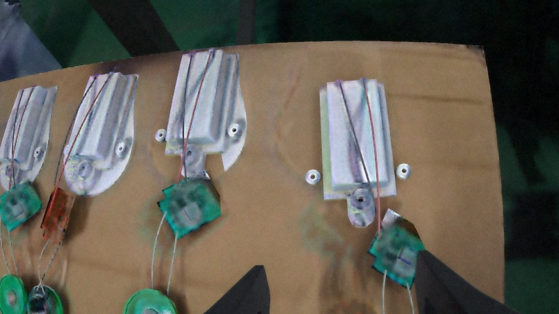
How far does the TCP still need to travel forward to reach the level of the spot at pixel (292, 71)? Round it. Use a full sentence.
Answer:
Measured along the approach axis, the fingertips are short of the spot at pixel (292, 71) by 12 cm.
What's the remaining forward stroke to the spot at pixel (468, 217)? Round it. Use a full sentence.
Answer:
The along-axis distance from the fingertips to the spot at pixel (468, 217) works out to 5 cm.
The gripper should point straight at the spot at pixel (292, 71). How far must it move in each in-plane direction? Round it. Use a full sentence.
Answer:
The gripper is lined up with the spot at pixel (292, 71) once it moves 2 cm to the left and 4 cm up.
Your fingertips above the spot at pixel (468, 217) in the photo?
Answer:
No.
